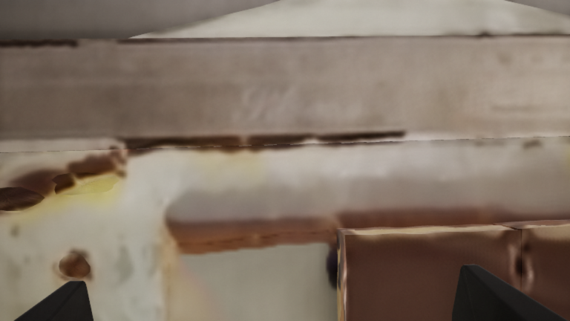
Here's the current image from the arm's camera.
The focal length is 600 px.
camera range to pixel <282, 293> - 20.0 cm
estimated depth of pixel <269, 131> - 20.0 cm
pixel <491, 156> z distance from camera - 20.3 cm
